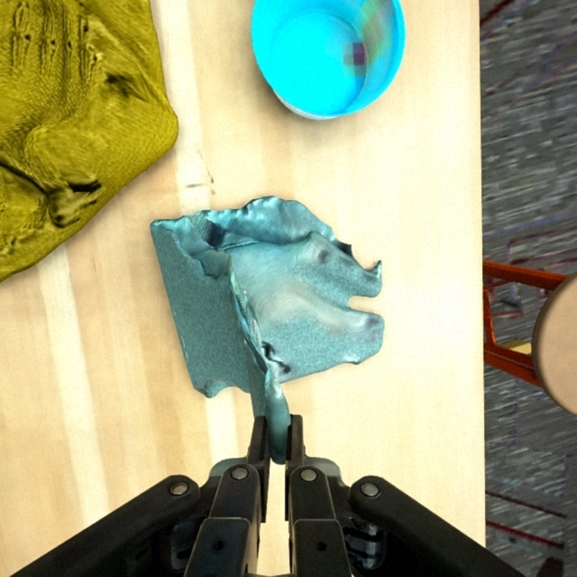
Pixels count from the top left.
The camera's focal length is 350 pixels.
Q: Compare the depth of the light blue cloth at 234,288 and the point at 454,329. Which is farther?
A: point at 454,329
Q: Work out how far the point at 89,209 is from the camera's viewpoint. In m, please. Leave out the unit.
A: 0.29
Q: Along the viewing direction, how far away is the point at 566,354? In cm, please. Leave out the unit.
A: 71
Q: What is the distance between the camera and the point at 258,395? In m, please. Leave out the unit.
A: 0.18
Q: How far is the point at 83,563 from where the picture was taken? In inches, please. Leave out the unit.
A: 3
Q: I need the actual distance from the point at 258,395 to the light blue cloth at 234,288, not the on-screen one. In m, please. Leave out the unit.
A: 0.06
